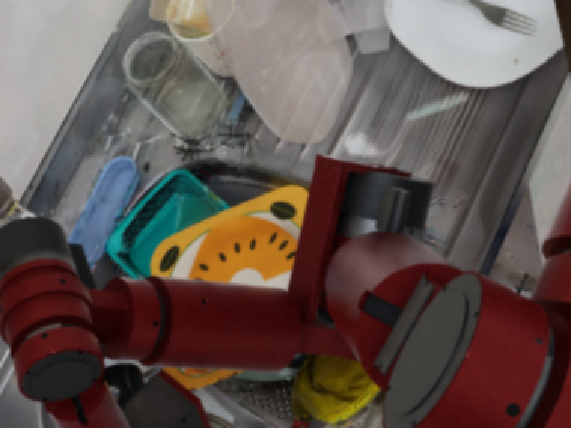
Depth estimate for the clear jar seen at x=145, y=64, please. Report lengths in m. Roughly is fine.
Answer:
1.3m
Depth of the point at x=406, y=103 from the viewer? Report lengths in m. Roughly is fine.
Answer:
1.3m
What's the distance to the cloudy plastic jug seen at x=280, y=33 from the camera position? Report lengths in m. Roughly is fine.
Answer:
1.1m
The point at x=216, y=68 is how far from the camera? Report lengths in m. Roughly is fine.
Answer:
1.3m
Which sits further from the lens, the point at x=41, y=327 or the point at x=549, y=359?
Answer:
the point at x=41, y=327
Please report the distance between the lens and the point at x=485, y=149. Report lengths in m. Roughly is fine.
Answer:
1.2m
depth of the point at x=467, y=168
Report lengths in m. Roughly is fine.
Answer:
1.2m
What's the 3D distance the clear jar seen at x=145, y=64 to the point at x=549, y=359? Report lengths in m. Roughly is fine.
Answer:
0.8m
